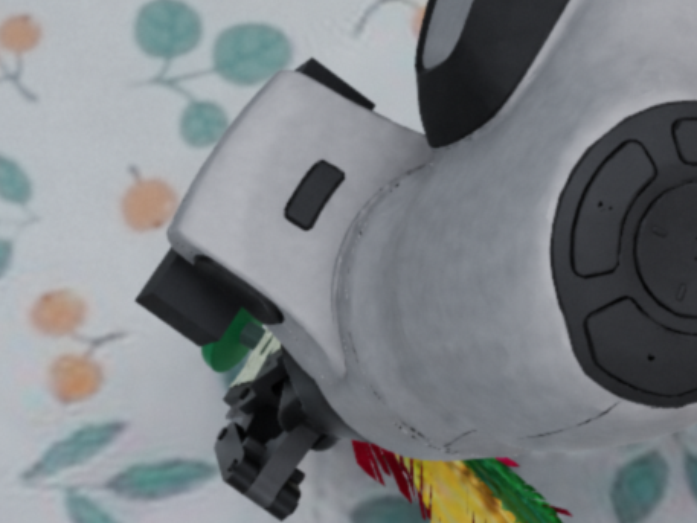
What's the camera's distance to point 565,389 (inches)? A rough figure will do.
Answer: about 19 inches
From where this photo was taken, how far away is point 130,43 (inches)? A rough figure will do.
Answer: about 35 inches
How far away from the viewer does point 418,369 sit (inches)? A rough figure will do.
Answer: about 22 inches
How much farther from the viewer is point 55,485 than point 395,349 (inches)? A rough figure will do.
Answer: about 11 inches
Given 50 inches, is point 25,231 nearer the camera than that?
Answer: yep
